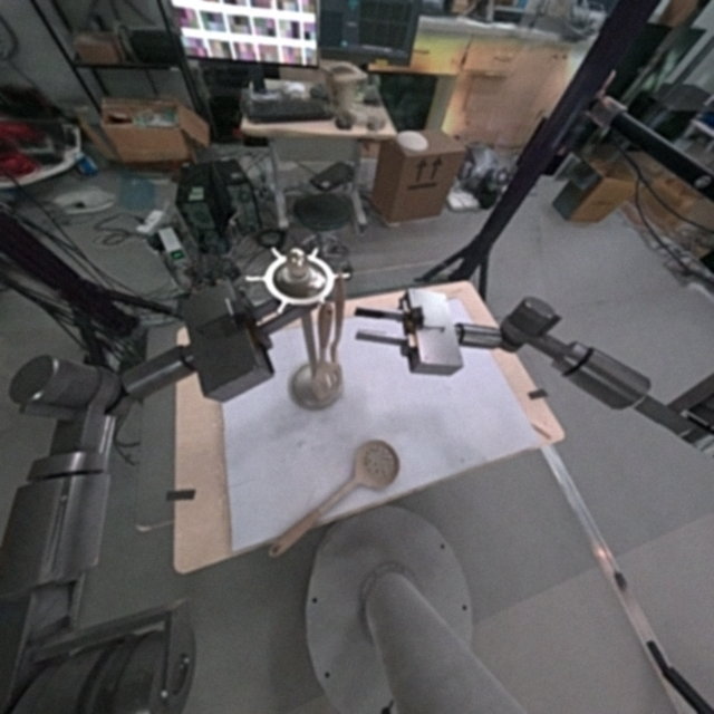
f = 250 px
<question>in the picture how much farther away the skimmer spoon at <362, 472> is than the solid spatula at <339, 320>
[inches]</question>
<answer>The skimmer spoon at <362, 472> is 6.2 inches farther back.</answer>
<question>How far does the steel utensil stand at <311, 277> lie from the point of view of this shot? [inches]</question>
<answer>That's 13.2 inches.</answer>
<question>the spot at pixel <132, 683> further from lens than the spot at pixel <485, 322>
(Y/N)</question>
<answer>N</answer>
<question>what depth is the spot at pixel <472, 319> at
[inches]</question>
<answer>Maybe 34.6 inches.</answer>
<question>How far are the skimmer spoon at <362, 472> and the solid spatula at <339, 320> from each other? [inches]</question>
<answer>Somewhere around 14.6 inches.</answer>
<question>Report the depth value at the spot at pixel <210, 402>. [inches]</question>
<answer>Close to 25.9 inches.</answer>
<question>how far away is the spot at pixel <227, 656> from the camera in this shot
[inches]</question>
<answer>About 34.2 inches from the camera.</answer>
